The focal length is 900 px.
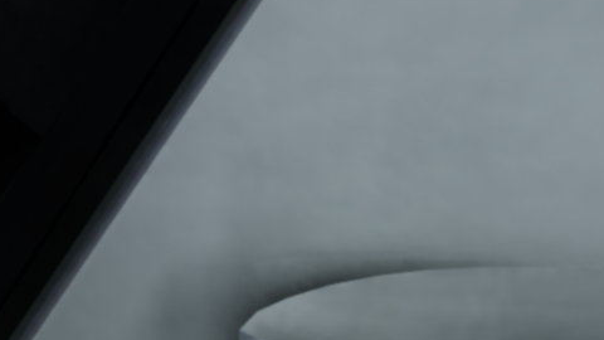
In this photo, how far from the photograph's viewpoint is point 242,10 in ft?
0.499

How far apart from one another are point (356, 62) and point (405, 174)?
0.068 ft

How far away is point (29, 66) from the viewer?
3.296 ft

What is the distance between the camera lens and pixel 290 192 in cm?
15.5

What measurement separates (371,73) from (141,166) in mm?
42

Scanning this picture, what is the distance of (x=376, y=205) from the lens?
0.509ft

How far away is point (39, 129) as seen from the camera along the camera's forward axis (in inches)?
39.99

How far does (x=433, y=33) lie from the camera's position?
15.1 cm

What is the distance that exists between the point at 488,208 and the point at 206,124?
5.0 cm

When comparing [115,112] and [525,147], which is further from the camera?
[115,112]

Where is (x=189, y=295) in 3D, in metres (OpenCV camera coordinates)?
(-0.020, 0.022, 0.158)

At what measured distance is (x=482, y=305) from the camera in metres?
0.155

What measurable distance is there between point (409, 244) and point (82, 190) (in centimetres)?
91.2

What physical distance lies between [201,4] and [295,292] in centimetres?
86.9

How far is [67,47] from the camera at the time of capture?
1002mm

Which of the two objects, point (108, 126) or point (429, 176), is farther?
point (108, 126)

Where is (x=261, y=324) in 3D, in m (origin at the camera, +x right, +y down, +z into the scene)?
(-0.007, 0.025, 0.143)

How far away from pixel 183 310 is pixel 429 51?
6.2 cm

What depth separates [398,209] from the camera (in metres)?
0.155

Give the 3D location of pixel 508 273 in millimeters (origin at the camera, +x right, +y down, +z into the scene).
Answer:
(35, 18, 155)
